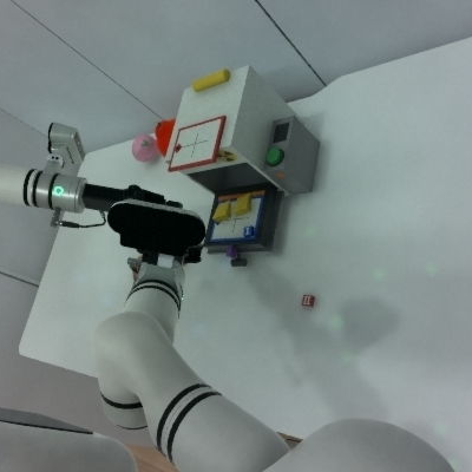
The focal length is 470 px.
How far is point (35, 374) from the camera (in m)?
1.352
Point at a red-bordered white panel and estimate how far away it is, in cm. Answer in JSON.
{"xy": [204, 143], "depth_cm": 72.8}
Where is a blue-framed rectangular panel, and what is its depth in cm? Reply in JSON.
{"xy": [233, 225], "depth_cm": 80.5}
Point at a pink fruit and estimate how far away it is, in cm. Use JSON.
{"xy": [143, 143], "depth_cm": 110.0}
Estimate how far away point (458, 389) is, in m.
0.530
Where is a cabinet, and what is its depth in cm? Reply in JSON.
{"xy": [256, 163], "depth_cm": 73.7}
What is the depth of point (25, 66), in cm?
105.5
